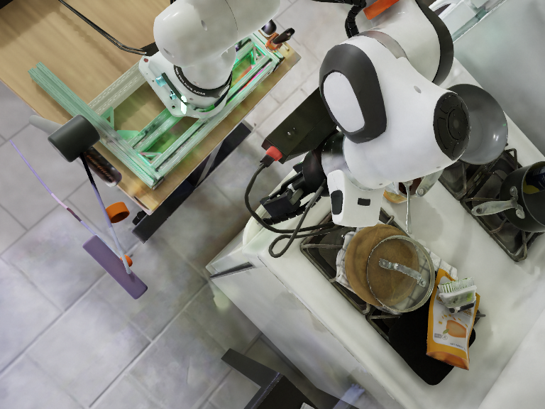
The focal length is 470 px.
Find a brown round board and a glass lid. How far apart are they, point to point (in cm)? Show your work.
Brown round board: pixel (362, 248), depth: about 101.6 cm
Glass lid: pixel (407, 277), depth: about 101.2 cm
Offset across the image: about 11.4 cm
Depth offset = 101.6 - 101.2 = 0.4 cm
Total distance = sqrt(offset across the image^2 + depth offset^2) = sqrt(11.4^2 + 0.4^2) = 11.4 cm
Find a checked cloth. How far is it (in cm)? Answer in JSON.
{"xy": [340, 258], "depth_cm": 101.6}
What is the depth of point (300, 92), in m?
2.133
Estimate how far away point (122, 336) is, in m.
1.737
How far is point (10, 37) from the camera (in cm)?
112.0
